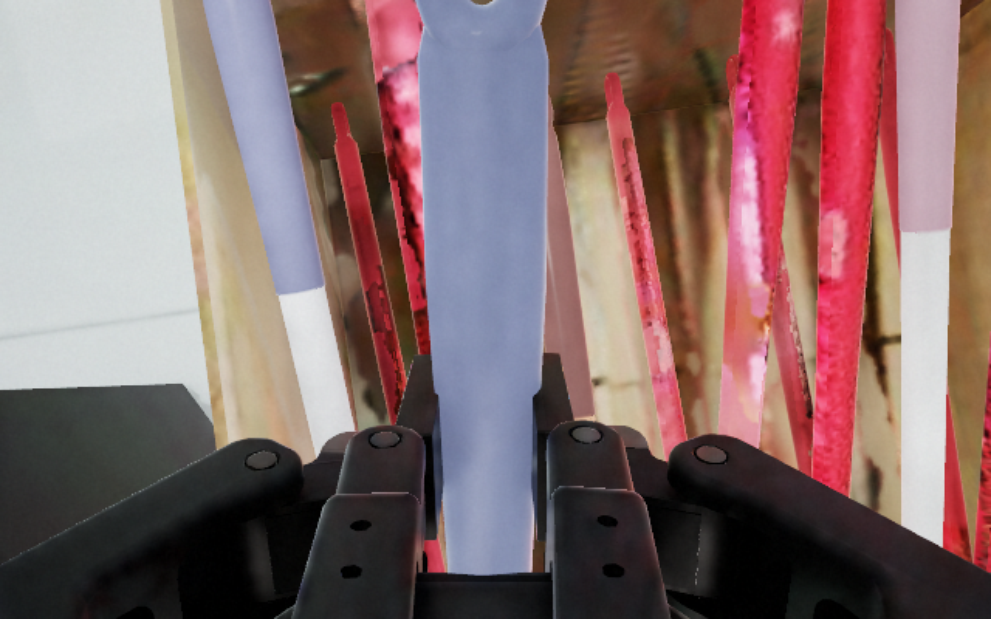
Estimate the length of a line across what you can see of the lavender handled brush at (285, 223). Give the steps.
True size ≈ 1.8 cm
Endpoints: (260, 229), (312, 217)
Size in the image = √((312 − 260)² + (229 − 217)²) = 53 px
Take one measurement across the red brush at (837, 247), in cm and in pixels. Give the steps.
True size ≈ 1.8 cm
Endpoints: (819, 246), (868, 249)
Size in the image = √((868 − 819)² + (249 − 246)²) = 49 px
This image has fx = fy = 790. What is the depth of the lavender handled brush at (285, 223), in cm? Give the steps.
Distance from the camera = focal length × true size / size in the image = 790 × 1.8 / 53 = 26.8 cm
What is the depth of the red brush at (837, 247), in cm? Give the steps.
Distance from the camera = focal length × true size / size in the image = 790 × 1.8 / 49 = 29.0 cm
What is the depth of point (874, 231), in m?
0.533
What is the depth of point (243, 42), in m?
0.255
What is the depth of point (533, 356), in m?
0.142
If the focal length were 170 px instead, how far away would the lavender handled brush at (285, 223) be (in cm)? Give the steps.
Distance from the camera = focal length × true size / size in the image = 170 × 1.8 / 53 = 5.8 cm
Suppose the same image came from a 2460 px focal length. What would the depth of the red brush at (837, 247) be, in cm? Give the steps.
Distance from the camera = focal length × true size / size in the image = 2460 × 1.8 / 49 = 90.4 cm
